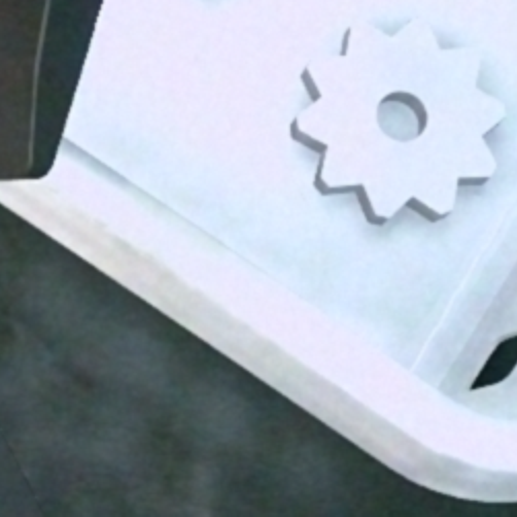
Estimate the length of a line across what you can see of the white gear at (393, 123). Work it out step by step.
Physical span ≈ 5.5 cm
Endpoints: (317, 189), (477, 53)
Span in the image = √((477 - 317)² + (189 - 53)²) = 210 px
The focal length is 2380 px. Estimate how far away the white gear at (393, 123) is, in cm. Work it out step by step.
Depth = focal length · physical span / span in the image = 2380 · 5.5 / 210 = 62.3 cm
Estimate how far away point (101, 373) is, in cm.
59.1
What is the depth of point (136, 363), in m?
0.59
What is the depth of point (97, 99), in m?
0.60
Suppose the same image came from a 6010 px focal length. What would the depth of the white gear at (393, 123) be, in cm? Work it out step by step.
Depth = focal length · physical span / span in the image = 6010 · 5.5 / 210 = 157.4 cm
